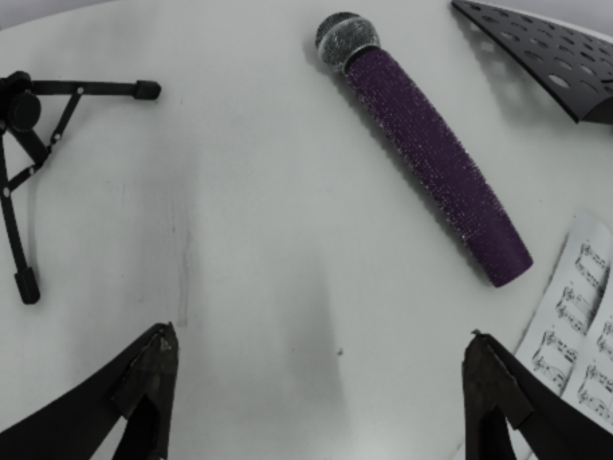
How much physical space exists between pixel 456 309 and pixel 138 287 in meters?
0.193

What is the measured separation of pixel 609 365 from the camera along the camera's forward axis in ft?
0.653

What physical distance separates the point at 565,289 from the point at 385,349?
14.8 centimetres

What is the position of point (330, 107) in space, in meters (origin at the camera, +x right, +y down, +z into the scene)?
(0.018, -0.092, 0.269)

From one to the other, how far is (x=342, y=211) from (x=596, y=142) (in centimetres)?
29.7

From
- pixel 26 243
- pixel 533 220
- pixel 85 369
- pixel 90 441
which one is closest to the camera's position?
pixel 90 441

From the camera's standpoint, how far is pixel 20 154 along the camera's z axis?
8.95 inches

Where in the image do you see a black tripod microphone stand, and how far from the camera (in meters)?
(12,116), 0.152 meters

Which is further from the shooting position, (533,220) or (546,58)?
(546,58)

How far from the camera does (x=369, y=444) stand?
0.583ft

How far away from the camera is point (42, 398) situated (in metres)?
0.166

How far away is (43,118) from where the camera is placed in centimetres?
24.2

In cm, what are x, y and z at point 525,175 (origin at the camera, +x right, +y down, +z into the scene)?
(17.9, -4.3, 26.3)

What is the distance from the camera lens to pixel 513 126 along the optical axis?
285 mm

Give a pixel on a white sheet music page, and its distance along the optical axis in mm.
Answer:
[577,276], 226 mm

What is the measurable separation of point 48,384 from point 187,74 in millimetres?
246

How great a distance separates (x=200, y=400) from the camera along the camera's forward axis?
0.591 ft

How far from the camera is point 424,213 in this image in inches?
9.40

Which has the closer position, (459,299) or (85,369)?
(85,369)

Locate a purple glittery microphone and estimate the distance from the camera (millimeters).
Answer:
[399, 107], 227 millimeters
